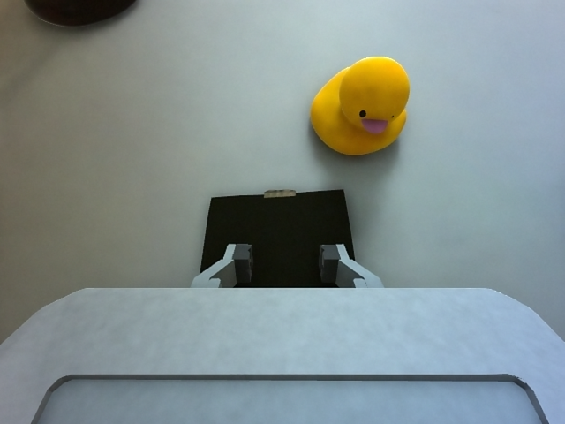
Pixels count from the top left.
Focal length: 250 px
Prompt: Let me know the depth of the spot at pixel (89, 113).
1. 10.9 cm
2. 20.6 cm
Response: 2.

Prompt: Which is more close to camera, the spot at pixel (514, 214) or the spot at pixel (124, 391)?
1. the spot at pixel (124, 391)
2. the spot at pixel (514, 214)
Response: 1.

Prompt: Between the yellow rubber duck at (342, 116) and the spot at pixel (259, 65), which is further from where the shot was taken?
1. the spot at pixel (259, 65)
2. the yellow rubber duck at (342, 116)
Response: 1.

Prompt: What's the camera depth reading for the spot at pixel (319, 190)?
1. 18.5 cm
2. 36.5 cm
3. 72.0 cm
4. 9.4 cm
Response: 1.

Prompt: Need to know the nearer one: the spot at pixel (361, 341) or the spot at pixel (381, 270).
1. the spot at pixel (381, 270)
2. the spot at pixel (361, 341)
Response: 2.

Prompt: Give an estimate of the distance between the spot at pixel (514, 214) and the yellow rubber duck at (342, 116).
1. 65.7 cm
2. 30.5 cm
3. 14.1 cm
4. 141.6 cm
Response: 3.

